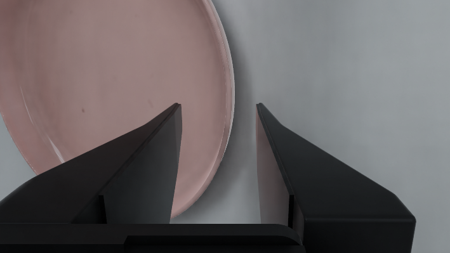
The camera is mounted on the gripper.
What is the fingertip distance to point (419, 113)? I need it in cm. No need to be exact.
It's 10 centimeters.
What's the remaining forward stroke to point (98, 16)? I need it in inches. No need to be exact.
4 inches ahead.
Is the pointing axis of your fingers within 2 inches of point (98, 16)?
no
